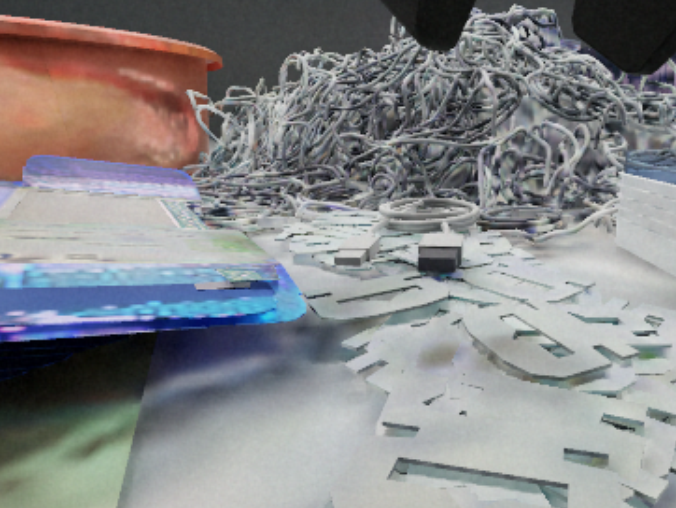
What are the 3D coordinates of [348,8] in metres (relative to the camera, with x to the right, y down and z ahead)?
(0.085, -0.719, 1.613)

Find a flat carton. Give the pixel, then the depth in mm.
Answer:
[146, 238], 173 mm

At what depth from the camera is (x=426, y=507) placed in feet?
0.181

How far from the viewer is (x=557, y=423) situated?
0.069m

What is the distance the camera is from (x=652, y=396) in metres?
0.074

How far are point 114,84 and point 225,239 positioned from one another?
270 millimetres

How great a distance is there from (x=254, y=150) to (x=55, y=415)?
1.258 feet

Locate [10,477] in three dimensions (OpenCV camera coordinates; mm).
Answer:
(-54, 41, 93)

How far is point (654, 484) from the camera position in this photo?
0.052m

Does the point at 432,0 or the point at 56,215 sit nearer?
the point at 432,0

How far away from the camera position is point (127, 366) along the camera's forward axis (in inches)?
5.16

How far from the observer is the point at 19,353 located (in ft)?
0.391

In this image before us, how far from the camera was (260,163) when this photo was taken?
455 mm

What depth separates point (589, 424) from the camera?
0.067 meters

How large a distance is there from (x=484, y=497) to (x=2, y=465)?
0.088 metres

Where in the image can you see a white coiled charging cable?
[464,215]

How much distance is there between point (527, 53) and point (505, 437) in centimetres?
34.5
